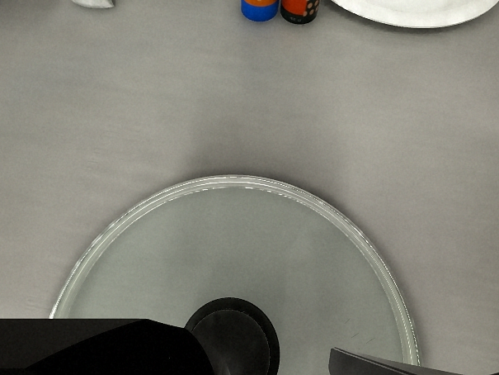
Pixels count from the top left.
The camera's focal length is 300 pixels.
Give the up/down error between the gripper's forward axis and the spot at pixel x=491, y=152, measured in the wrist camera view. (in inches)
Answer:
Around 1.9 in up, I think.
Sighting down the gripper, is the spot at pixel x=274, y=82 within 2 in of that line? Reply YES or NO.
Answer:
NO
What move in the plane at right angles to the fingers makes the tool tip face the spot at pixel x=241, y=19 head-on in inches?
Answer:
You'd go 0.1 in left and 6.6 in up.
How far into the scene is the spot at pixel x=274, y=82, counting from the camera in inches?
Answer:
11.3 in.
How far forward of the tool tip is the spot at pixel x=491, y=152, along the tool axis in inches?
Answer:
Around 6.5 in forward.
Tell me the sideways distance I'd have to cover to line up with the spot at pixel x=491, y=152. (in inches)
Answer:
For the spot at pixel x=491, y=152: 8.6 in right.
